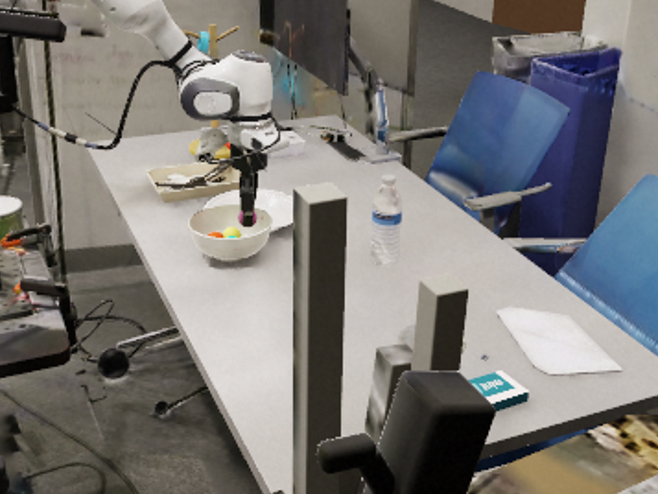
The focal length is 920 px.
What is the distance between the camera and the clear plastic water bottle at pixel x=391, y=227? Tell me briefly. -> Depth: 1.87 meters.
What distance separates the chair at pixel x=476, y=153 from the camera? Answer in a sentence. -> Its depth is about 2.73 meters.
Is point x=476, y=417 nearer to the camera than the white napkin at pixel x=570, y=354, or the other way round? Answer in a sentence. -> Point x=476, y=417 is closer.
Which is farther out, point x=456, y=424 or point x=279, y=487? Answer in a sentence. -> I think point x=279, y=487.
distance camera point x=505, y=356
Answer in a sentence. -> I'd estimate 1.63 meters.
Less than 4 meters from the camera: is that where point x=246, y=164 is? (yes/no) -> yes
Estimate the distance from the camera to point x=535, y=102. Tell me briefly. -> Approximately 2.60 meters.
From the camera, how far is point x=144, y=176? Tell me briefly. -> Depth: 2.32 meters.
